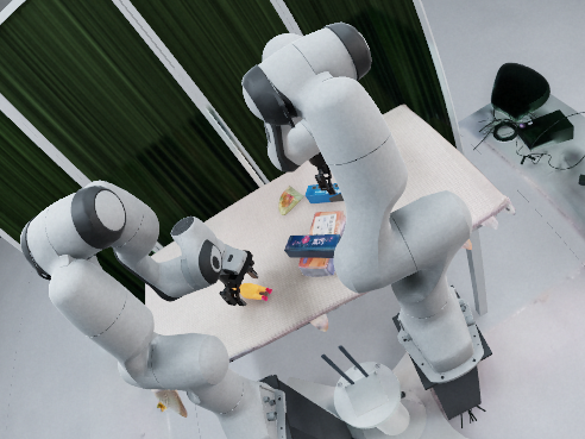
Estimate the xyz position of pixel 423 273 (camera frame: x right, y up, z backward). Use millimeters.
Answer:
(237, -94, -719)

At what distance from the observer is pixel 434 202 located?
0.655 m

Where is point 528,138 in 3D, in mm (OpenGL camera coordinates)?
(1232, 429, -1906)

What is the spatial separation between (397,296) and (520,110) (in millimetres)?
1835

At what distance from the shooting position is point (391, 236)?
64.6 centimetres

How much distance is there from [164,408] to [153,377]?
1479 millimetres

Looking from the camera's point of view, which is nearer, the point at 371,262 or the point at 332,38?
the point at 332,38

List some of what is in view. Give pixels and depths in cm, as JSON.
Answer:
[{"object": "black rounded shell", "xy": [532, 94], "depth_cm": 204.9}, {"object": "dark blue box", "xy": [329, 243], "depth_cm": 111.3}]

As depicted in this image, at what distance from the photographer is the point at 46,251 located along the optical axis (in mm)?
588

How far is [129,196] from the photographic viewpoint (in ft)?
2.419

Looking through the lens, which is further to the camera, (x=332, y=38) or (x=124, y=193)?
(x=124, y=193)

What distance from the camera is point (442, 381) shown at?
0.819 metres

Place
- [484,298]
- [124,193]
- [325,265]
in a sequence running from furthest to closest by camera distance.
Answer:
[484,298] → [325,265] → [124,193]

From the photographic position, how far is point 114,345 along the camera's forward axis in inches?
24.52

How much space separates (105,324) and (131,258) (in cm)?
22.7

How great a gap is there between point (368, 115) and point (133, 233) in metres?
0.472

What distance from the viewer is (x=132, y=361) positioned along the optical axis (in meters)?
0.672

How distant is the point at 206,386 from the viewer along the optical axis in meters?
0.702
